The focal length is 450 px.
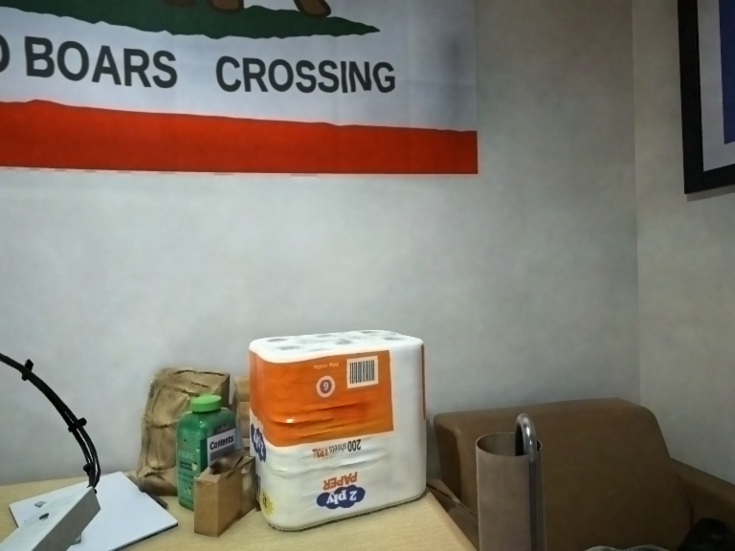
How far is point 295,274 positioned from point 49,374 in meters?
0.557

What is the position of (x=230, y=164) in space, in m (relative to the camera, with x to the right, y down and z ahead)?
(-0.316, -0.257, 1.026)

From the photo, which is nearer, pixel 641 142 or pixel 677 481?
pixel 677 481

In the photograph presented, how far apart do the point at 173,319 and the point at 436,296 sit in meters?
0.631

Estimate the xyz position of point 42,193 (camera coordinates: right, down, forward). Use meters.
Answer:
(-0.686, -0.173, 0.941)

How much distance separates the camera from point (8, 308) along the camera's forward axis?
36.44 inches

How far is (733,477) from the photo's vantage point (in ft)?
3.398

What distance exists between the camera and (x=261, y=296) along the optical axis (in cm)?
104.4

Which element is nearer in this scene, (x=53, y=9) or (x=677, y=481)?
(x=53, y=9)

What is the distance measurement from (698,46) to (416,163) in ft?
2.394

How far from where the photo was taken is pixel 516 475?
11.80 inches

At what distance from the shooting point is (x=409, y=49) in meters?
1.123

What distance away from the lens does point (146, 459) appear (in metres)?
0.900

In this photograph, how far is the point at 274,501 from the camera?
735 millimetres

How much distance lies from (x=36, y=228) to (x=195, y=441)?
1.886 feet

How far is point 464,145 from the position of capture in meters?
1.161

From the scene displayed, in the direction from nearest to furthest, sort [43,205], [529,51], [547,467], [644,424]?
[43,205], [547,467], [644,424], [529,51]
